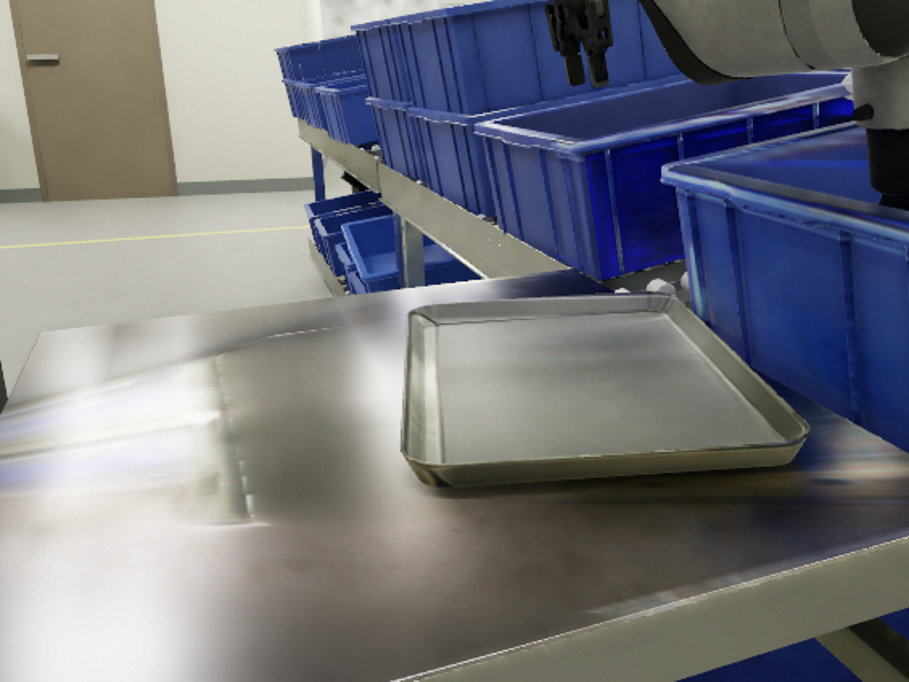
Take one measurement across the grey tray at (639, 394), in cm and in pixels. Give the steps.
Physical size ≈ 26.5 cm
Edges: (402, 398), (759, 376)
Apparent size = √((759 - 402)² + (398 - 376)²) = 358 px
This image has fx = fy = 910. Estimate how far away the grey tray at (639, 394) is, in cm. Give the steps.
Distance from the camera = focal length × physical size / apparent size = 910 × 26.5 / 358 = 67.4 cm
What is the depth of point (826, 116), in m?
1.15
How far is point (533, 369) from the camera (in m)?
0.74
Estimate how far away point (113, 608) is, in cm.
43.7
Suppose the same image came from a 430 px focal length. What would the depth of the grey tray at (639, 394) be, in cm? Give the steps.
Distance from the camera = focal length × physical size / apparent size = 430 × 26.5 / 358 = 31.8 cm
